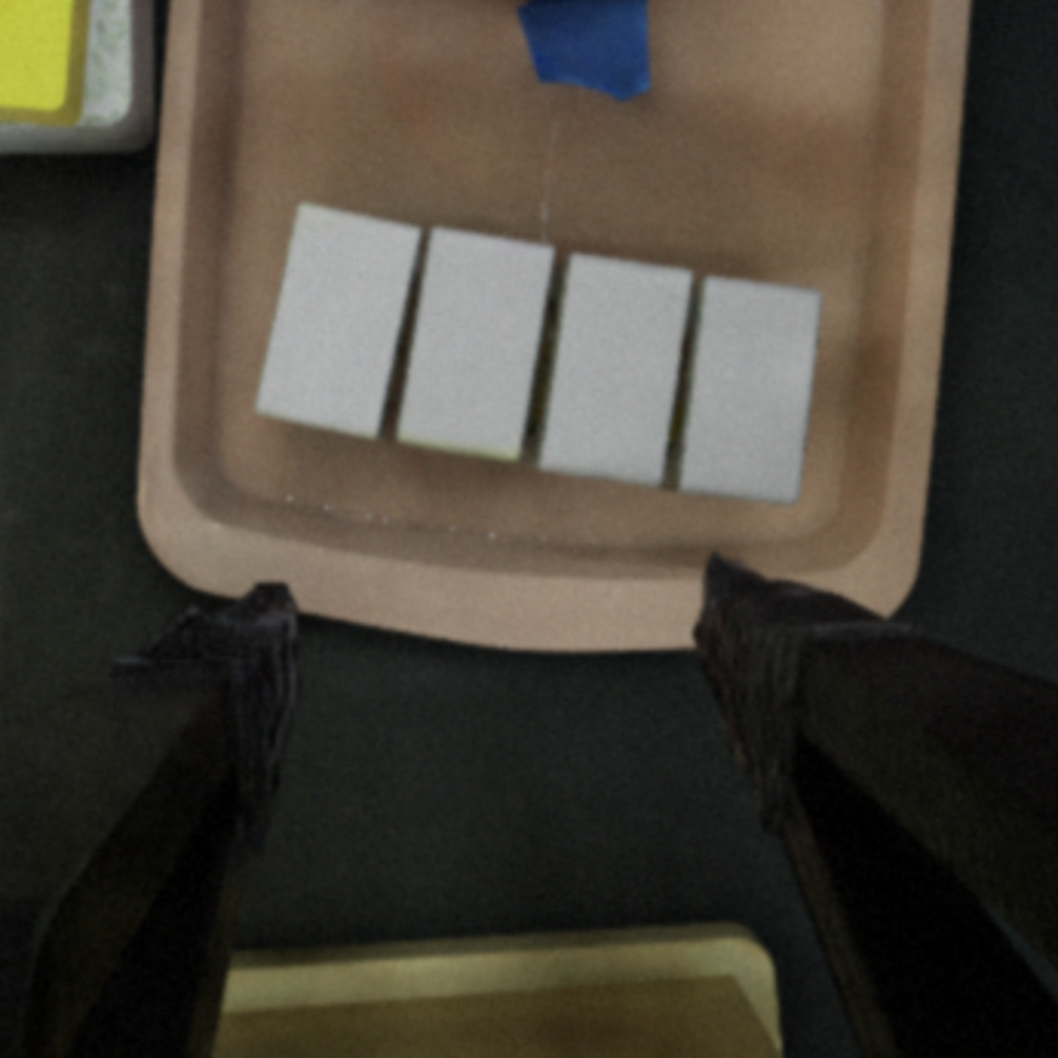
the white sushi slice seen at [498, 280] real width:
2 centimeters
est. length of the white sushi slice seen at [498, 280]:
4 centimeters
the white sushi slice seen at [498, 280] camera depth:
21 centimeters
